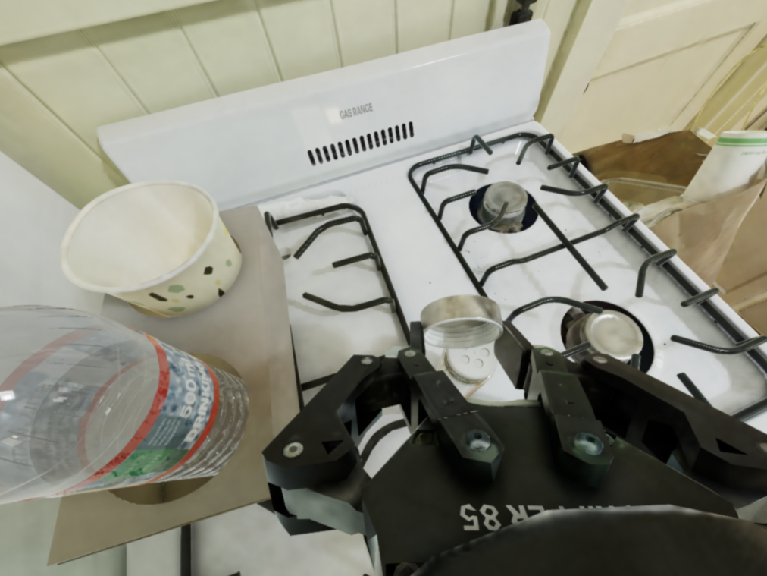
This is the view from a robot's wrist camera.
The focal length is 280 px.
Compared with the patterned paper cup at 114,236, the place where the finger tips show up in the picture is lower.
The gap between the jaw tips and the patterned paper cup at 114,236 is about 9.5 inches.
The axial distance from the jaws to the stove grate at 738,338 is 5.1 inches.
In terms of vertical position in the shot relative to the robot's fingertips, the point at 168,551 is further down.
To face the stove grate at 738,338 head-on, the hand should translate 12.9 inches right and 2.4 inches down.
